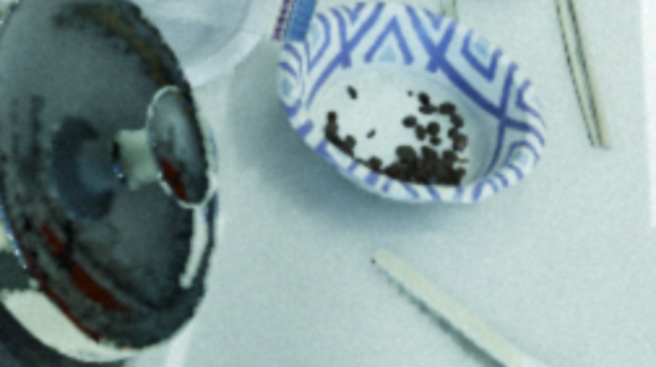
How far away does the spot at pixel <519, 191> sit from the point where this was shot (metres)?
~0.663 m

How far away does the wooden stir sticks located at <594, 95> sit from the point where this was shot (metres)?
~0.733 m

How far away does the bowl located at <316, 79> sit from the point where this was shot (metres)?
~0.659 m

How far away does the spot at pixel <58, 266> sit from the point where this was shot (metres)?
~0.355 m

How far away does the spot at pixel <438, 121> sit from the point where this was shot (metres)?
~0.678 m

